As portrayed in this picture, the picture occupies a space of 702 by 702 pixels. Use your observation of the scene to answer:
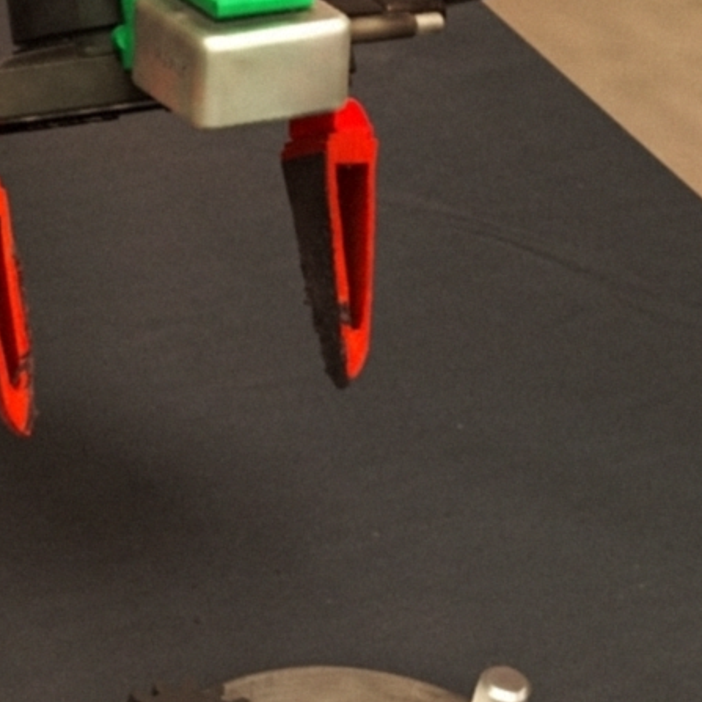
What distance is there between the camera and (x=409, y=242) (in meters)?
1.203

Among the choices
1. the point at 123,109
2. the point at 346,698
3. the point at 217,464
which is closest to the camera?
the point at 123,109

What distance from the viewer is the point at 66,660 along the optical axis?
3.293ft

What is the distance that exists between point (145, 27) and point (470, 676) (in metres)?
0.251

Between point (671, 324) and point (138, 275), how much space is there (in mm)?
179

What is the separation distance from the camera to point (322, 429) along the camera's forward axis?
3.648 feet

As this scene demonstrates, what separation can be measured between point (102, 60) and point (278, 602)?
0.675 ft

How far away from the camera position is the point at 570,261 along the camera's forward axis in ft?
3.982

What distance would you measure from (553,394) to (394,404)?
2.17 inches

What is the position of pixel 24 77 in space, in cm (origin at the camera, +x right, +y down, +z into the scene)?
(-8.1, -6.8, 89.3)

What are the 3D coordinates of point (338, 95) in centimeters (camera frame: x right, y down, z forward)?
(-0.3, -6.2, 86.9)

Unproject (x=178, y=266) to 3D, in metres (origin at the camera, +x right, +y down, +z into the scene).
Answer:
(-0.056, -0.027, 1.165)

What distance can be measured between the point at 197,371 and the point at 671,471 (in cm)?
15.2

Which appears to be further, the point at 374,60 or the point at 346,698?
the point at 374,60

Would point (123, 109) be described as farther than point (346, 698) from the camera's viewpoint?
No

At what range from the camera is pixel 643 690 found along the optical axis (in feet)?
3.426

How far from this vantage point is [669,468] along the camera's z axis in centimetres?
113.2

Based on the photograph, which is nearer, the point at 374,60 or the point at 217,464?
the point at 217,464

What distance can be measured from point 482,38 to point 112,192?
19.0 cm

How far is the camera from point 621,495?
1.116 meters

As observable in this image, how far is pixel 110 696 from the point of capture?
3.267 feet

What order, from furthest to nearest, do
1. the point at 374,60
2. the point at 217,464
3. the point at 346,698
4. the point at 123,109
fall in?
1. the point at 374,60
2. the point at 217,464
3. the point at 346,698
4. the point at 123,109

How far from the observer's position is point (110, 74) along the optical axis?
904 mm
